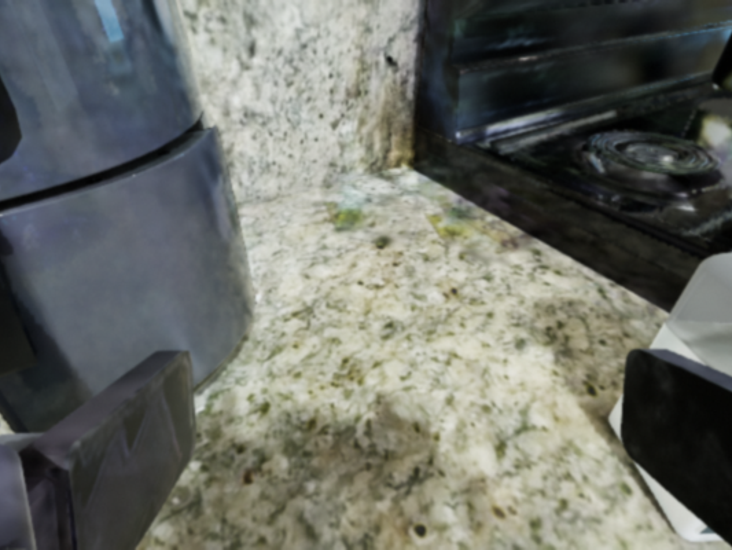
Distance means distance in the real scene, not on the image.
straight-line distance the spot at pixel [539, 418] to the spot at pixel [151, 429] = 0.266 meters
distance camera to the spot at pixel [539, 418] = 0.276 meters
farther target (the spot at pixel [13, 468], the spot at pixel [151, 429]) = the spot at pixel [151, 429]
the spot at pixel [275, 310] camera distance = 0.352 meters
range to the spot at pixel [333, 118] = 0.500 meters
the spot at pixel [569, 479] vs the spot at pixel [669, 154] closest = the spot at pixel [569, 479]
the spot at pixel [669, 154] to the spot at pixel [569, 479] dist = 0.390 meters
